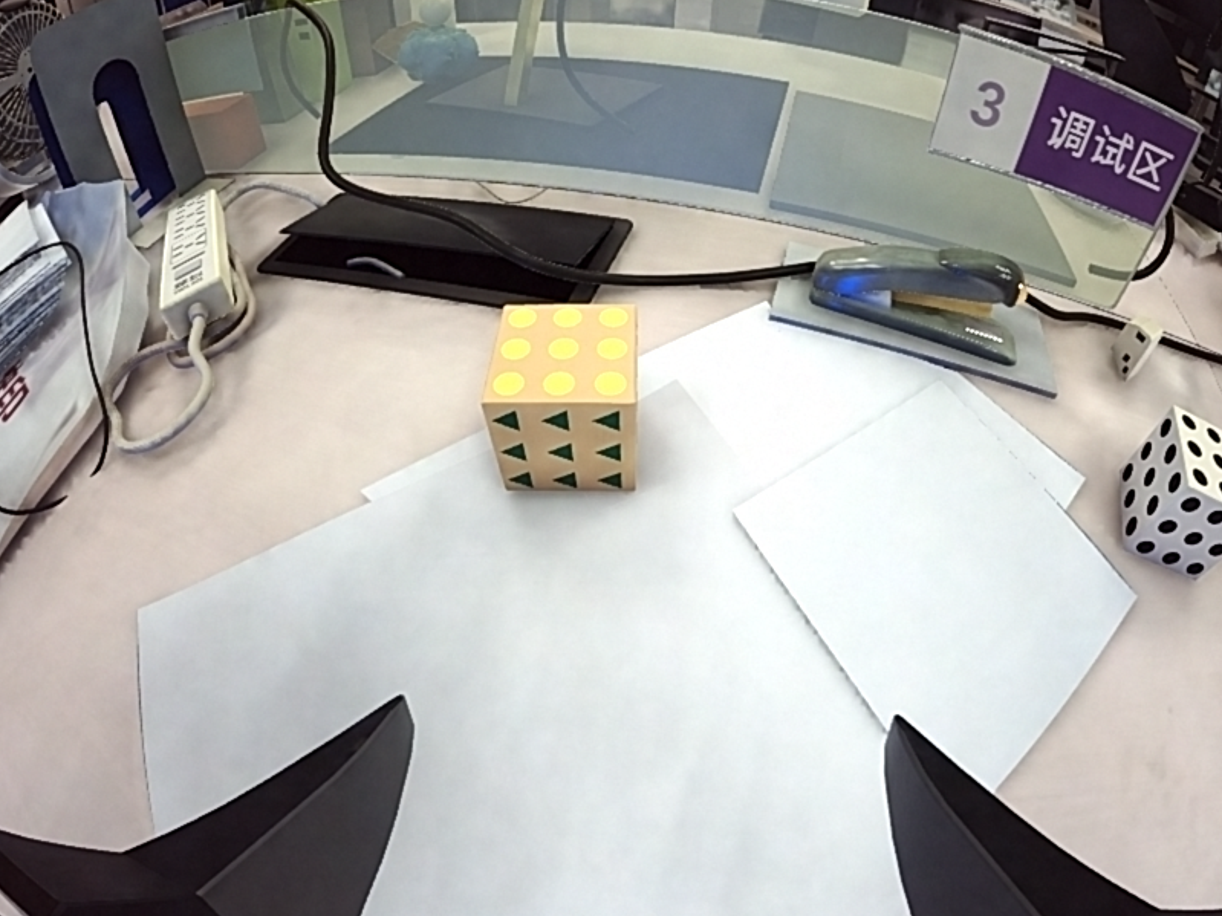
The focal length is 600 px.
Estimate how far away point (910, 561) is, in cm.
23.9
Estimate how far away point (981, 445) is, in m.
0.283
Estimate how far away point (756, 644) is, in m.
0.216
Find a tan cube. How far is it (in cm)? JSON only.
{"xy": [589, 428], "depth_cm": 22.4}
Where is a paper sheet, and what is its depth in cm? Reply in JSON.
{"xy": [901, 543], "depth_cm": 24.4}
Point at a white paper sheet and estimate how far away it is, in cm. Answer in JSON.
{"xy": [762, 376], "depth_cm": 30.9}
